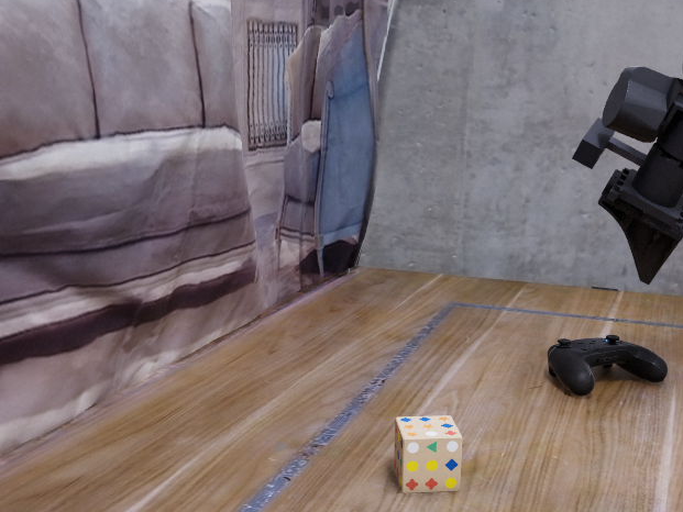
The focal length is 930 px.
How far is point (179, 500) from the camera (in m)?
0.850
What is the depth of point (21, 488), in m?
0.863
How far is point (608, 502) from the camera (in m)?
0.875
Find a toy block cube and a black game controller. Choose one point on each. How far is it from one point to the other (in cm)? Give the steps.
Toy block cube: at (428, 444), depth ~ 86.9 cm
Black game controller: at (569, 362), depth ~ 116.8 cm
Offset in the image plane ~ 18.7 cm
Depth offset = 116.8 - 86.9 = 29.9 cm
Straight-line distance = sqrt(offset in the image plane**2 + depth offset**2) = sqrt(18.7**2 + 29.9**2) = 35.3 cm
